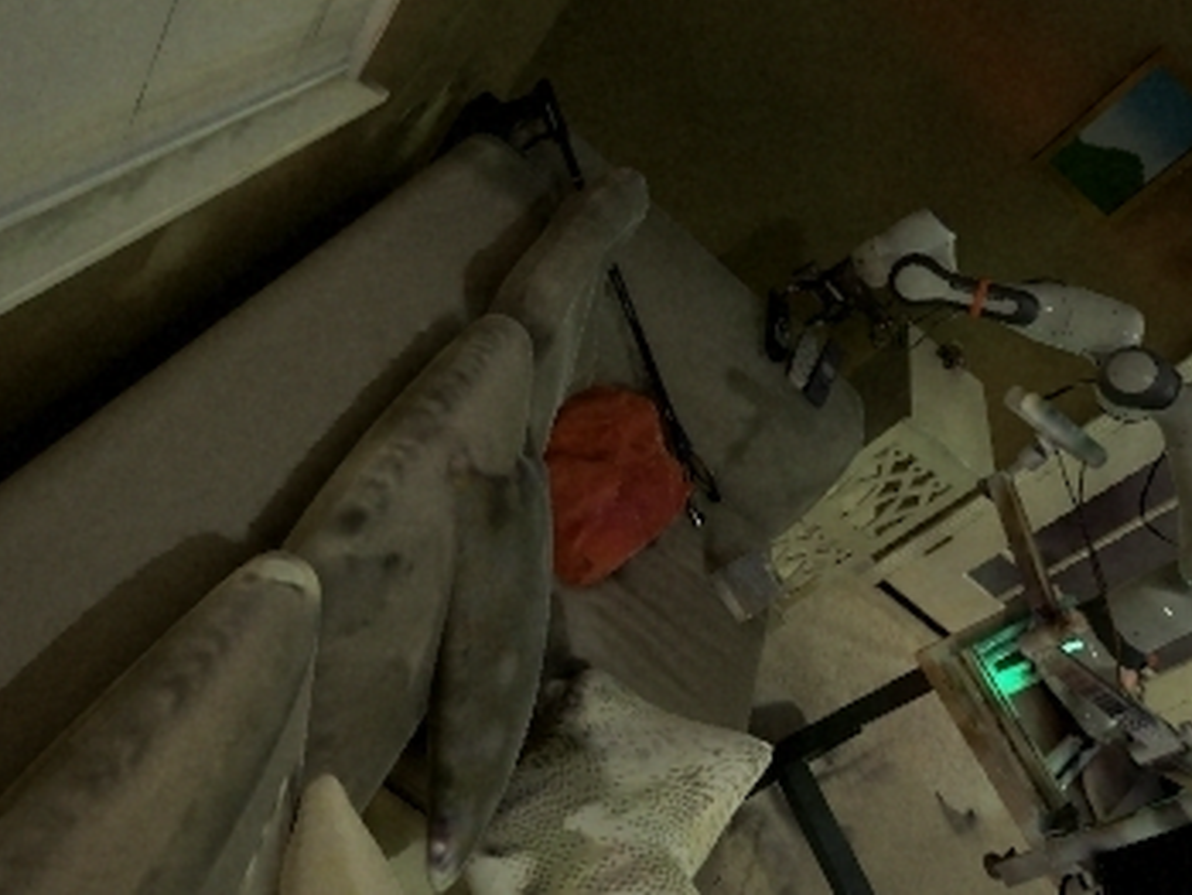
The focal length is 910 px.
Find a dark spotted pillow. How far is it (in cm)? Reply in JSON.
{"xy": [473, 647], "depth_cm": 101.0}
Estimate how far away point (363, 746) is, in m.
0.93
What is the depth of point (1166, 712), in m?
2.83
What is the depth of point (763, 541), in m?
1.93
